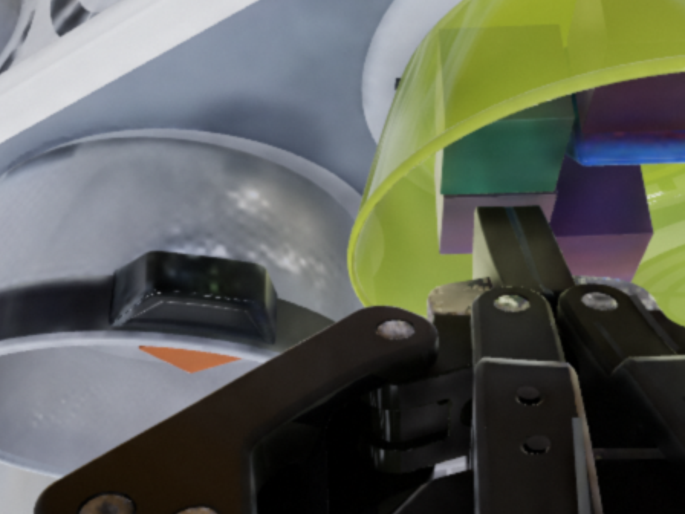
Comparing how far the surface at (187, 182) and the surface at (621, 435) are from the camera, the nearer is the surface at (621, 435).
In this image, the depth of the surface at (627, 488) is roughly 9 cm.
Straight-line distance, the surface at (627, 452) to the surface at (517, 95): 6 cm.
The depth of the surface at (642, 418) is 10 cm.
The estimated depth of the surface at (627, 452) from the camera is 10 cm.
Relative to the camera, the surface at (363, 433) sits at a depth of 12 cm.
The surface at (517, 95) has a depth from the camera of 14 cm.
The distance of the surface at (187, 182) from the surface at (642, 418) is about 14 cm.
